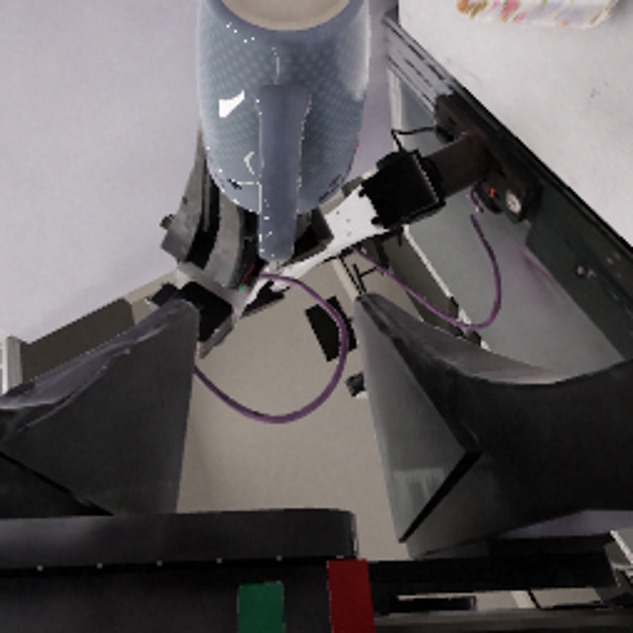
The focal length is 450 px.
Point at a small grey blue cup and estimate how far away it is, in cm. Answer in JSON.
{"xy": [250, 21], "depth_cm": 12.1}
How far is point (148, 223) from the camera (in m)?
0.865
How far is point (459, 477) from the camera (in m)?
0.080
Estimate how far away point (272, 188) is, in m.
0.143
